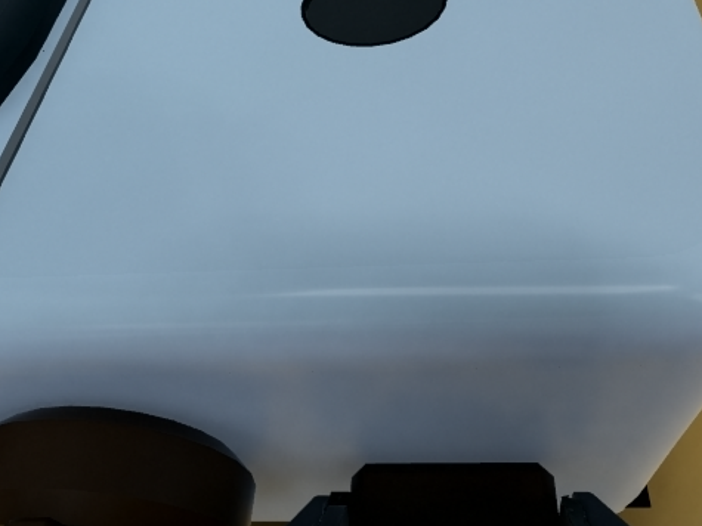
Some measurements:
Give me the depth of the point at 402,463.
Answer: 9.5 cm
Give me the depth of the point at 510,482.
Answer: 8.9 cm
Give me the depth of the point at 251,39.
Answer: 9.6 cm
